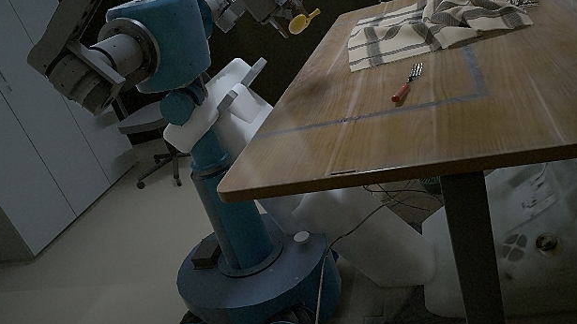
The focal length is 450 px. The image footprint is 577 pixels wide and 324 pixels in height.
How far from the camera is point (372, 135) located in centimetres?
82.6

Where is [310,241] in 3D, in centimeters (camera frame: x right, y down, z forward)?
(7.7, 28.3, 160.7)

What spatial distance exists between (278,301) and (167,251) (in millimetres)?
1151

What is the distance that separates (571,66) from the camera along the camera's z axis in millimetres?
821

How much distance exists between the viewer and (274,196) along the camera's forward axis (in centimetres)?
78.3

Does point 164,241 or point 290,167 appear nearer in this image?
point 290,167

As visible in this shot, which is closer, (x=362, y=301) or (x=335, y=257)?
(x=362, y=301)

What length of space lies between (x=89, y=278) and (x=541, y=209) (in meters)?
2.148

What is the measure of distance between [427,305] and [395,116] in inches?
36.70

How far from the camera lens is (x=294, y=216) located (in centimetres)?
162.3

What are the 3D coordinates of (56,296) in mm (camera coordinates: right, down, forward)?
(-1199, 697, 2338)

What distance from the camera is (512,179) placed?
1631 mm

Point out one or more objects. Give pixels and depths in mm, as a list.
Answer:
- yellow toy banana (300, 21): 1106 mm
- red-handled fork (394, 98): 908 mm

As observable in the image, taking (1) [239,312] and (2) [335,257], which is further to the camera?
(2) [335,257]

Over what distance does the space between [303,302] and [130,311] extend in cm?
95.7

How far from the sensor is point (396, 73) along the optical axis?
1089 millimetres

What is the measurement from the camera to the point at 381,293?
1.665m

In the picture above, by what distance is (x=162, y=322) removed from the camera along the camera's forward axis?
1.900 meters
